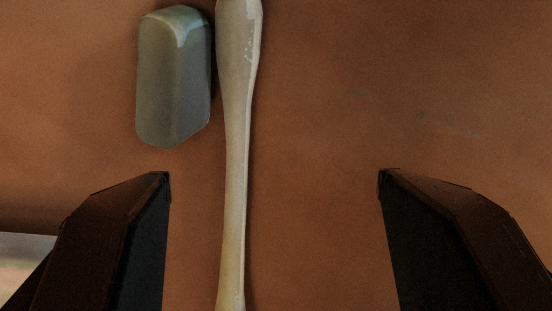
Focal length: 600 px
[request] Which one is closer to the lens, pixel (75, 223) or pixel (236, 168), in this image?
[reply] Pixel (75, 223) is closest.
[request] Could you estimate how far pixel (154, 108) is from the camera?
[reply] It's 4.3 inches away.
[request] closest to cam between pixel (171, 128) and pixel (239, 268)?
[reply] Pixel (171, 128) is closer.
